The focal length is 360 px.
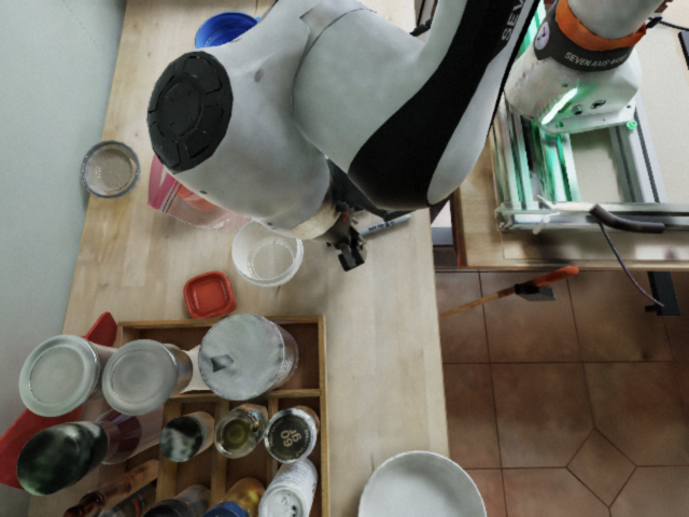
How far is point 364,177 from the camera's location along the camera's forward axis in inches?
8.95

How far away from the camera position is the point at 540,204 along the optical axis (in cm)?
58.1

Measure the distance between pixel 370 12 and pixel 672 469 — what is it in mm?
1808

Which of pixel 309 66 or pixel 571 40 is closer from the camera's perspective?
pixel 309 66

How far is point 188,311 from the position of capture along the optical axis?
50.9cm

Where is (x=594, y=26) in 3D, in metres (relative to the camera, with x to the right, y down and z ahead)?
(0.323, -0.299, 0.469)

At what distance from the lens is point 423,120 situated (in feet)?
0.630

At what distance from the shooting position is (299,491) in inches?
14.05

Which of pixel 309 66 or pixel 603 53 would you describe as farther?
pixel 603 53

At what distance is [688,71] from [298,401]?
0.954 m

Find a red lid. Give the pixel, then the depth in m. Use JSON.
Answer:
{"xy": [199, 302], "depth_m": 0.520}

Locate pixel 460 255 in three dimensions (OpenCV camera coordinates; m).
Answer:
(0.195, -0.005, 0.612)

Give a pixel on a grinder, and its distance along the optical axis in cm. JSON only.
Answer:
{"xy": [129, 371], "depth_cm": 31.3}

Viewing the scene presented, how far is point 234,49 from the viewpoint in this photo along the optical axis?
21.4 cm

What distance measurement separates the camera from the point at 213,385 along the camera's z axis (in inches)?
14.01

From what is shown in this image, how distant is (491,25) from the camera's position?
0.556 feet

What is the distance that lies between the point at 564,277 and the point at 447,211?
3.286 feet

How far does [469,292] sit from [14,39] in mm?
1414

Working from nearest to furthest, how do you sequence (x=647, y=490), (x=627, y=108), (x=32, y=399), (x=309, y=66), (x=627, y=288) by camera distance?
(x=309, y=66), (x=32, y=399), (x=627, y=108), (x=647, y=490), (x=627, y=288)
